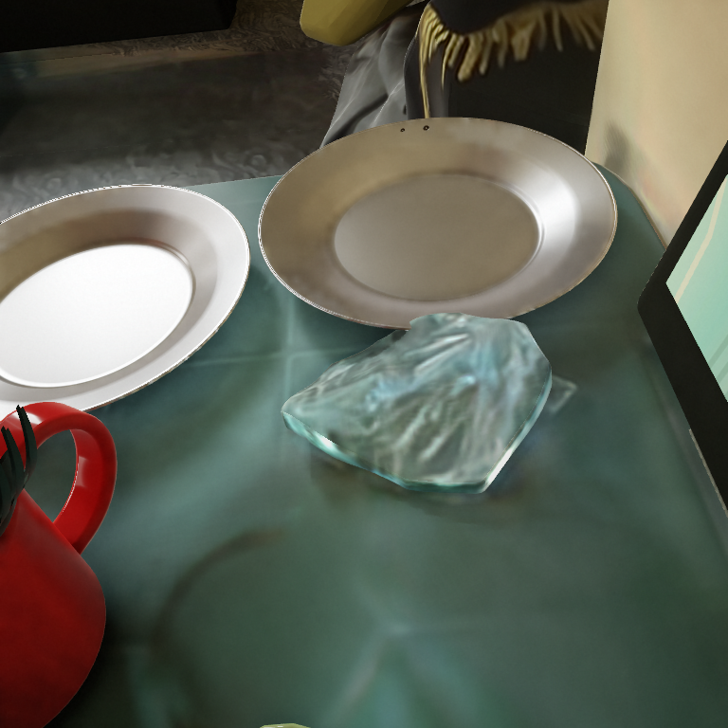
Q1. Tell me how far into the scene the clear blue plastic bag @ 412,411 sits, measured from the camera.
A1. About 302 millimetres.

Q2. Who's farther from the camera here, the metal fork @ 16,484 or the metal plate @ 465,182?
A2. The metal plate.

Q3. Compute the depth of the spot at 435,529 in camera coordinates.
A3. About 285 millimetres.

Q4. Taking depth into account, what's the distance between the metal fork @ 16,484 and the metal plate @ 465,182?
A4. About 367 millimetres.

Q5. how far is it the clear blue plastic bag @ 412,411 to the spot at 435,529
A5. About 53 millimetres.

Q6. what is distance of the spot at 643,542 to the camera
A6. About 271 millimetres.

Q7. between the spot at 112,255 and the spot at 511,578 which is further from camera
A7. The spot at 112,255.

